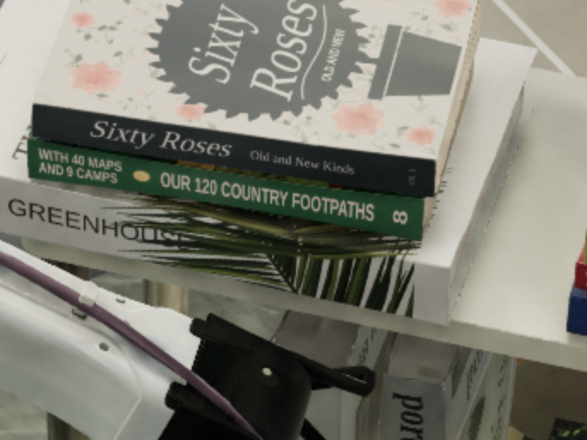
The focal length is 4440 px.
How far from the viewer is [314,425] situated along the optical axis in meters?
2.222

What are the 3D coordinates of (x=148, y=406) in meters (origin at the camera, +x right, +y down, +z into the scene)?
(-0.067, 0.086, 2.053)

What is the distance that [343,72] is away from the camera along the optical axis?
2133 mm

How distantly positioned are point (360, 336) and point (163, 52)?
7.57 inches

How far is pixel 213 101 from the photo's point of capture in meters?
2.117

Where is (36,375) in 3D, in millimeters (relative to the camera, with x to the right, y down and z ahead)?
(-120, 73, 2065)

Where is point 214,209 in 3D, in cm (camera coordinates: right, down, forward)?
(-3.8, -0.5, 213.9)

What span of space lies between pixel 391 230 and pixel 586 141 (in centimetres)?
16.3

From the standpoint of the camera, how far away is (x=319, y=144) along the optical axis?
2095mm

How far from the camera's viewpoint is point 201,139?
210.5 cm

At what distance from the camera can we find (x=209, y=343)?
208.2 centimetres

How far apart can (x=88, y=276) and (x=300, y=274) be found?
5.10 inches

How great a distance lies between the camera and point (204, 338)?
82.01 inches

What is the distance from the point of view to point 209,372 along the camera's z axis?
2069mm

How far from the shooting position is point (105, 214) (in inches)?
84.65

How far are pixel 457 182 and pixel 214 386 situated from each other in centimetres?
17.5
